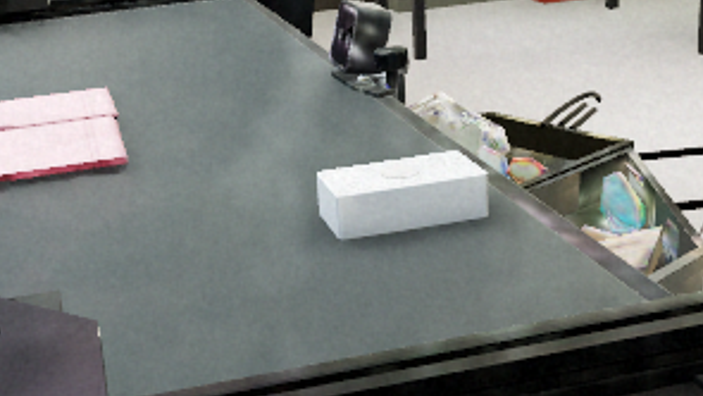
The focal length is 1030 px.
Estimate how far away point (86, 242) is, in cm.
46.9
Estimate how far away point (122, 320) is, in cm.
38.9
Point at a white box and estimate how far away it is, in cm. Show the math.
Pixel: (384, 184)
Edge pixels: (319, 207), (485, 182)
Size in the image = √((485 − 319)² + (207 − 182)²) = 168 px
Actual size ≈ 7.4 cm
Depth = focal length × actual size ÷ size in the image = 1030 × 7.4 ÷ 168 = 45.4 cm
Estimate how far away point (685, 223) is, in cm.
129.7
